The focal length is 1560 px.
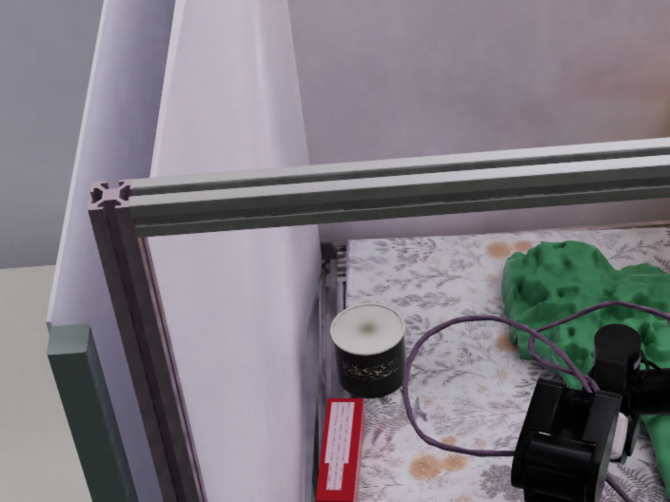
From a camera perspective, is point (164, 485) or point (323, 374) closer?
point (164, 485)

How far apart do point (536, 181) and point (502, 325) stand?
1321 millimetres

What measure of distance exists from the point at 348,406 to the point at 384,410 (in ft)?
0.220

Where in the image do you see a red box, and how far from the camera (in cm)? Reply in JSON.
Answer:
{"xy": [342, 437], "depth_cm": 216.9}

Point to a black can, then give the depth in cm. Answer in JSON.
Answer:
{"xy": [353, 379], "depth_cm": 225.3}

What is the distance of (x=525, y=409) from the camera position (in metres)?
2.230

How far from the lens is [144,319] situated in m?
1.136

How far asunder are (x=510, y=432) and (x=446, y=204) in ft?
3.887

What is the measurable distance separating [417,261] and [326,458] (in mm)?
451

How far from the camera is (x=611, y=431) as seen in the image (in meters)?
1.660

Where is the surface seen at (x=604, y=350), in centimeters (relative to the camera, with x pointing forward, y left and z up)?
(188.2, -32.4, -12.0)

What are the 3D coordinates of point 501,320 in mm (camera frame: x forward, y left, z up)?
(1864, -198, -83)

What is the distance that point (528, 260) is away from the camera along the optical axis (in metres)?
2.343

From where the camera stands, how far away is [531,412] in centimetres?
167.7

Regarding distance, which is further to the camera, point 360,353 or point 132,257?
point 360,353

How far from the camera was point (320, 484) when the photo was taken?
6.929 ft

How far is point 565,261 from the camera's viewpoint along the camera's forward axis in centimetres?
231.6

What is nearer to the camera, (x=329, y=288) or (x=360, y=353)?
(x=360, y=353)

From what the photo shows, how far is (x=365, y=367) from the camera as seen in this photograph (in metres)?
2.227
